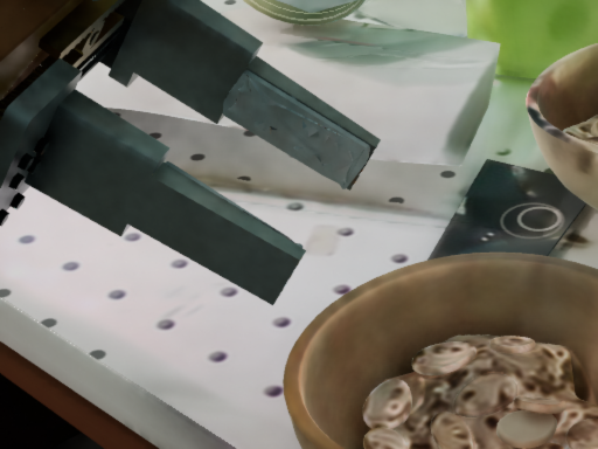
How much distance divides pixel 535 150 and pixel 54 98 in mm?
266

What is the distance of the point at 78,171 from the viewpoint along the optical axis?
1.342 ft

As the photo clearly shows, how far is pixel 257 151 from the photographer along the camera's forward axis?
2.070 feet

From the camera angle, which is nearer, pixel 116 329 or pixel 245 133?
pixel 116 329

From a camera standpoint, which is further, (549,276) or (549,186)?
(549,186)

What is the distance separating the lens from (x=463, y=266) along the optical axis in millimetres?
473

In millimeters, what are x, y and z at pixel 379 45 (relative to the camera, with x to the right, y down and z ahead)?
(30, -67, 647)

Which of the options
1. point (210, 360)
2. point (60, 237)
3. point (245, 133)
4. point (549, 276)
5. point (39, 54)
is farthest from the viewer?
point (245, 133)

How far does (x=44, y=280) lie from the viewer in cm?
56.1

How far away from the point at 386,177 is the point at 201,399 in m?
0.141

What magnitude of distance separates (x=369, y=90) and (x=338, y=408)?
17.8 centimetres

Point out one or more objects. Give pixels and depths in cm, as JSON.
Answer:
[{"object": "small oval disc", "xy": [478, 403], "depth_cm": 45.1}]

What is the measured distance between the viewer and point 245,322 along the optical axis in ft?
1.748

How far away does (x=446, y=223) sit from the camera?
0.577 meters

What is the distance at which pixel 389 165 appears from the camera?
0.615 metres

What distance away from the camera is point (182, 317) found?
21.15 inches

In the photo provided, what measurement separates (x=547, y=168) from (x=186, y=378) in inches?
6.60

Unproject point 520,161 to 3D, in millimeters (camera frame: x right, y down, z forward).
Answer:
(78, -22, 612)
